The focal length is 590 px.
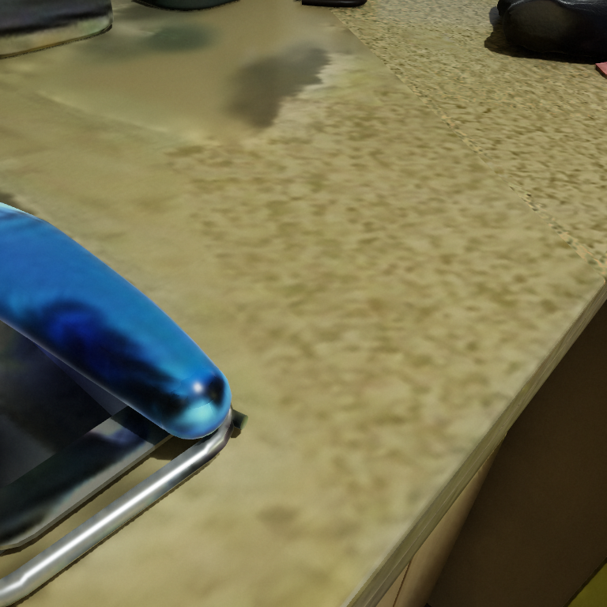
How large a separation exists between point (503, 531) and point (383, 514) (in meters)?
0.554

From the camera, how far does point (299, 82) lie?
1.326 ft

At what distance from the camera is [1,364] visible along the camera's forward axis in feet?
0.850

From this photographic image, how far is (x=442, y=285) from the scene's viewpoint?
25.3 cm

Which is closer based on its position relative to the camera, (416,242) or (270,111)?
(416,242)

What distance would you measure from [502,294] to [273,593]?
0.508 feet

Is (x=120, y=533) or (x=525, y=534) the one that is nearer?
(x=120, y=533)

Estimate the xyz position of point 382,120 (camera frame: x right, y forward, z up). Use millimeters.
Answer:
(49, 368, 114)

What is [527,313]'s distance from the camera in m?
0.243

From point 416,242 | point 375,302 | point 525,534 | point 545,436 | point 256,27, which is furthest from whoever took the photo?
point 525,534

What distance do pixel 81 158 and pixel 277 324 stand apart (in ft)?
0.533

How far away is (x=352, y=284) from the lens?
0.823ft

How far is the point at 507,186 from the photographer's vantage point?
1.038 ft

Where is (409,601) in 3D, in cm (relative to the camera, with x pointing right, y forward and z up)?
(11.6, 64.7, -32.7)

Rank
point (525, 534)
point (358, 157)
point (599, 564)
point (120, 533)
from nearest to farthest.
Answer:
point (120, 533) < point (358, 157) < point (599, 564) < point (525, 534)

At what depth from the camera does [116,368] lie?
0.564 ft

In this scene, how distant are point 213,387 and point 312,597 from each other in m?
0.062

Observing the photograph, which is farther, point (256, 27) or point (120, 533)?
point (256, 27)

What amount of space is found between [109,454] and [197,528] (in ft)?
0.114

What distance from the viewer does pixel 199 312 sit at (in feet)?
0.766

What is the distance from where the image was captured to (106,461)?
0.175m

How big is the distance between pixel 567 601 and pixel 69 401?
617 mm

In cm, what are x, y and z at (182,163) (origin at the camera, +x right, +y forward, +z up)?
(-6.5, 31.7, 7.5)
